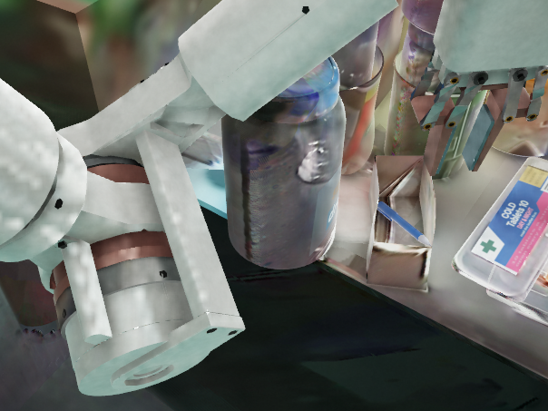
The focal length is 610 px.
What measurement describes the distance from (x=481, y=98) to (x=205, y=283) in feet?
1.746

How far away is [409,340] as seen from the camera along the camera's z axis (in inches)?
26.88

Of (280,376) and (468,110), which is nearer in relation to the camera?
(468,110)

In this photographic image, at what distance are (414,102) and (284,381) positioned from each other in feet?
1.947

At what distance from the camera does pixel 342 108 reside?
576mm

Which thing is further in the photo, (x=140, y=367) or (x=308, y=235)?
(x=308, y=235)

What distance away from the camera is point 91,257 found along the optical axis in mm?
281

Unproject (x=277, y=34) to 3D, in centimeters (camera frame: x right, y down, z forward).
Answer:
(0.1, -7.8, 27.6)

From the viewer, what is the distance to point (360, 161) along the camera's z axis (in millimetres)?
776

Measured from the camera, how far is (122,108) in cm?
31.4

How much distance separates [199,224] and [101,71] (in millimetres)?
430

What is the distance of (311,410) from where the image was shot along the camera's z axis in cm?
93.8

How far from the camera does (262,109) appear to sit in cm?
53.4

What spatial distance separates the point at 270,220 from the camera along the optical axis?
0.613 metres

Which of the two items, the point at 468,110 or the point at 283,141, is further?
the point at 468,110

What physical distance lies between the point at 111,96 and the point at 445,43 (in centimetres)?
42.9

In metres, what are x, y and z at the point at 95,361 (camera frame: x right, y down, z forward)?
(-0.078, 0.069, 0.268)
